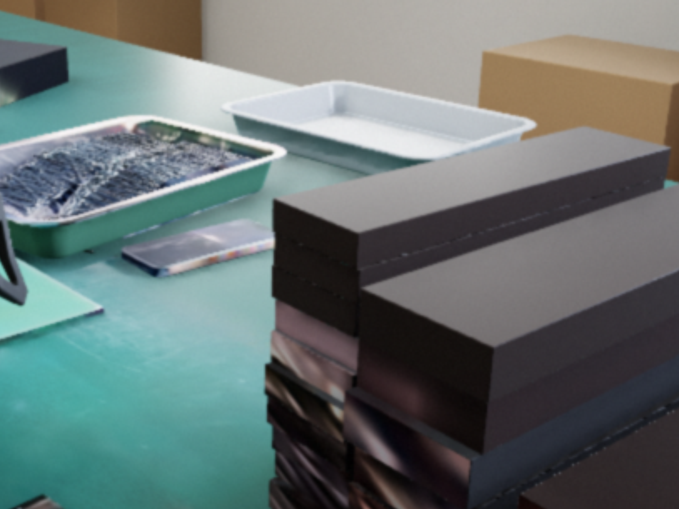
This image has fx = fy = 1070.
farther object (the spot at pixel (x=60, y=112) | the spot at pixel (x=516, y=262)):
The spot at pixel (x=60, y=112).
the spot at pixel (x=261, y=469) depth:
703 millimetres.
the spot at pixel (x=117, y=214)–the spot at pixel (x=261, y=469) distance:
431 millimetres.
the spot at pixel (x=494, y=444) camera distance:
449 millimetres.
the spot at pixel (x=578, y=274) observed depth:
501 millimetres.
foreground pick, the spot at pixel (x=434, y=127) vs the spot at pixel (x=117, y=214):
The spot at pixel (x=117, y=214).
